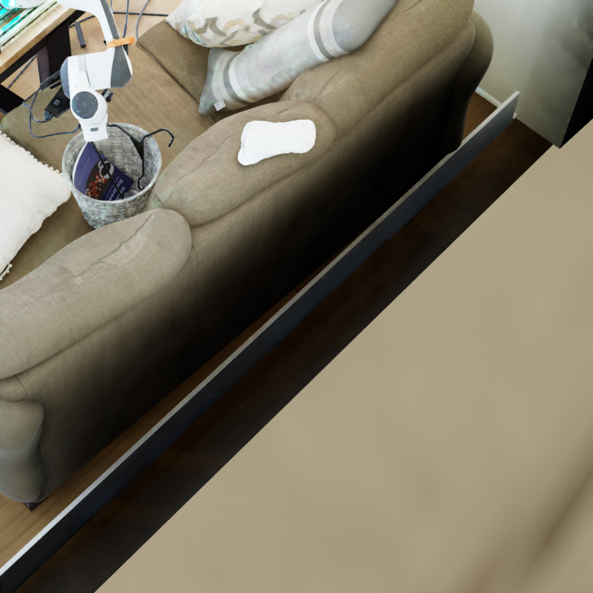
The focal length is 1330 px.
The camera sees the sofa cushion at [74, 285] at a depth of 340 cm.
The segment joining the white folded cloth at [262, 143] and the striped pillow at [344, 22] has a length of 48 cm.
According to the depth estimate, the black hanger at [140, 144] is 387 cm from the camera.
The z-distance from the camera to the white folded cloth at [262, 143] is 365 cm.
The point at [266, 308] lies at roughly 429 cm from the camera.
